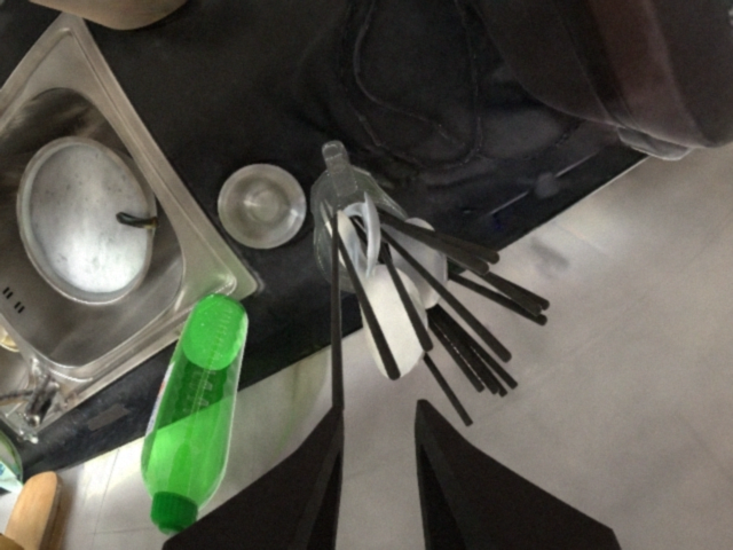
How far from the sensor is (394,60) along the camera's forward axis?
0.287 metres

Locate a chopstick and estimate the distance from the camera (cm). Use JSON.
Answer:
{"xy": [462, 351], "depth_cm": 18.1}

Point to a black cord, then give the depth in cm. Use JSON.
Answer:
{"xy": [368, 91], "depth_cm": 28.3}

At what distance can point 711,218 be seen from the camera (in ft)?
0.657

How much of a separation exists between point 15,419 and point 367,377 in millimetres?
807

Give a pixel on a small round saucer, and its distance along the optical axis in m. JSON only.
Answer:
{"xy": [280, 213], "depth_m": 0.336}

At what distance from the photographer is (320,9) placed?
0.252m

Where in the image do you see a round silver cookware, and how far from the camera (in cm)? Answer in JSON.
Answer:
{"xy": [61, 240], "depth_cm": 39.0}

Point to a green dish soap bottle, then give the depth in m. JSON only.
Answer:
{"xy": [207, 386], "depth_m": 0.248}

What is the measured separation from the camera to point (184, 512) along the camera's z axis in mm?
179

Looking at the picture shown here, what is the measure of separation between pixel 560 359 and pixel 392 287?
130 mm

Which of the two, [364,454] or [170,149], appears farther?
[170,149]

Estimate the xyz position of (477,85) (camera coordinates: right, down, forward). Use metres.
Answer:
(0.115, -0.198, 0.309)

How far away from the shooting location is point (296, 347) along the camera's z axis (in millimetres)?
362

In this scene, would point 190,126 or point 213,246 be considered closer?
point 190,126

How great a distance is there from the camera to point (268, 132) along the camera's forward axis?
11.85 inches

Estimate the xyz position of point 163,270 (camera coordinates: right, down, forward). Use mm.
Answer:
(-350, -7, 523)

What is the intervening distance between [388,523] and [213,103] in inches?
14.54

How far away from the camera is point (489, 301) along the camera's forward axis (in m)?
0.287

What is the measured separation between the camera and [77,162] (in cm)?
34.8

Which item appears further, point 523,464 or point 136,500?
point 136,500

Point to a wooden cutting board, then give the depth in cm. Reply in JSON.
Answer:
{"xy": [47, 485], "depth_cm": 32.9}

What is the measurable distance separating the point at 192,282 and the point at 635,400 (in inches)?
16.84
